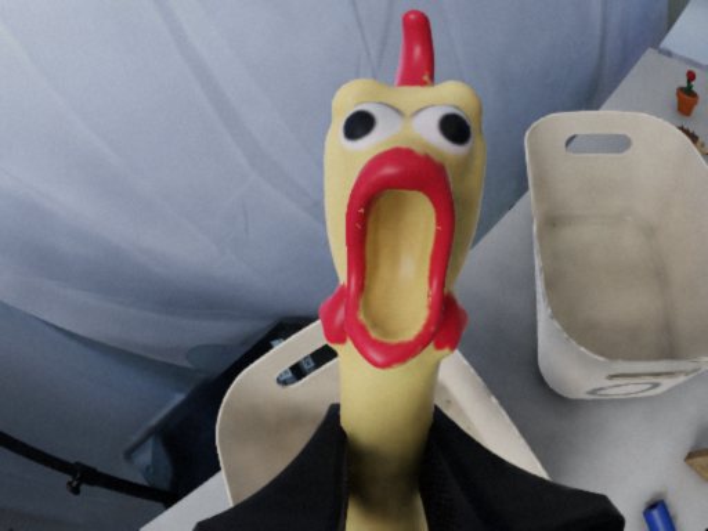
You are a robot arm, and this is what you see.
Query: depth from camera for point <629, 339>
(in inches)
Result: 10.3 inches
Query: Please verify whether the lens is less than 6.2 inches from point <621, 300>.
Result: no
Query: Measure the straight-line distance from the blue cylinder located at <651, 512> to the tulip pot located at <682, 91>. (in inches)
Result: 24.7 inches
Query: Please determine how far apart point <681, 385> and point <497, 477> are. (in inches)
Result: 13.5 inches
